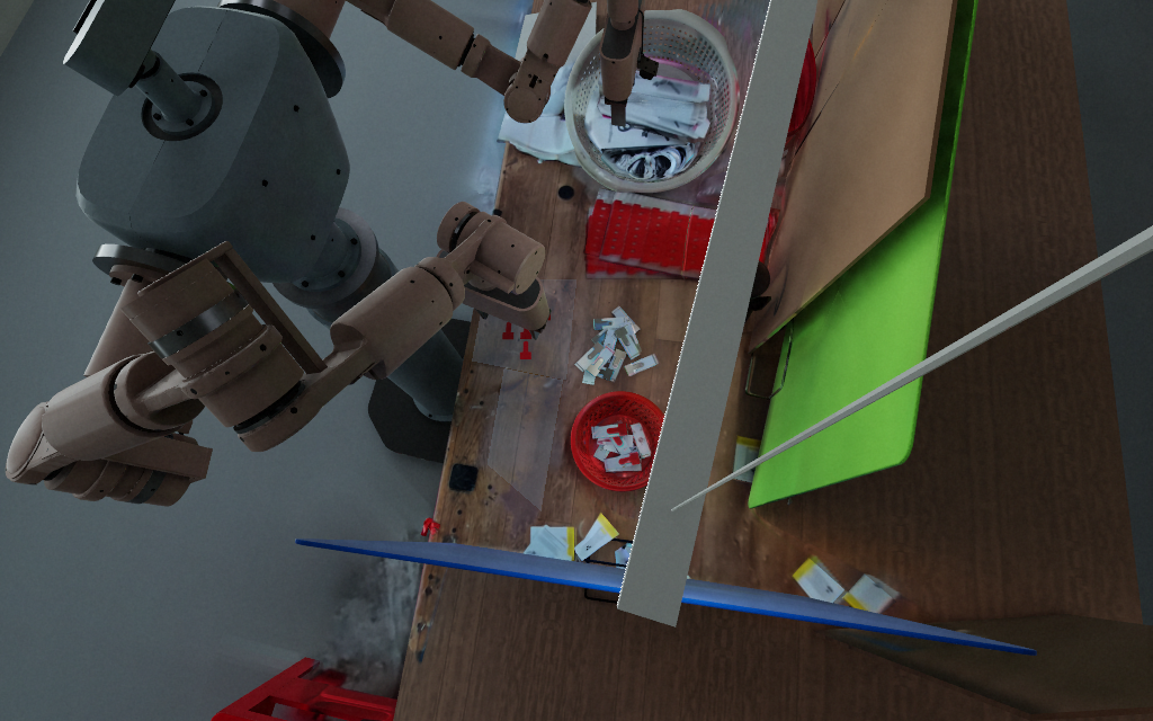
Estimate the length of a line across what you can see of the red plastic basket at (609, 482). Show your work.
Actual span ≈ 17.1 cm
Endpoints: (602, 487), (625, 392)
Span in pixels = √((625 − 602)² + (487 − 392)²) = 98 px
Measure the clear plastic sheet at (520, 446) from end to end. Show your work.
Actual span ≈ 21.4 cm
Endpoints: (514, 487), (533, 374)
Span in pixels = √((533 − 514)² + (487 − 374)²) = 115 px
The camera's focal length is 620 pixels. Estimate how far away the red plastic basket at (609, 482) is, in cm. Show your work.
Distance from the camera = focal length × actual span ÷ span in pixels = 620 × 17.1 ÷ 98 = 108.2 cm
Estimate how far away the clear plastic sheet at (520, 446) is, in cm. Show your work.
Distance from the camera = focal length × actual span ÷ span in pixels = 620 × 21.4 ÷ 115 = 115.4 cm
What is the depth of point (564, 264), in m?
1.245
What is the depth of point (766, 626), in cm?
103.3
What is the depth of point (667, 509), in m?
0.432
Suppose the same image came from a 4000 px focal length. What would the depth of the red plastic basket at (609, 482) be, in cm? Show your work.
Distance from the camera = focal length × actual span ÷ span in pixels = 4000 × 17.1 ÷ 98 = 698.0 cm
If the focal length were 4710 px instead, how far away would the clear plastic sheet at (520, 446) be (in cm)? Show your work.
Distance from the camera = focal length × actual span ÷ span in pixels = 4710 × 21.4 ÷ 115 = 876.5 cm
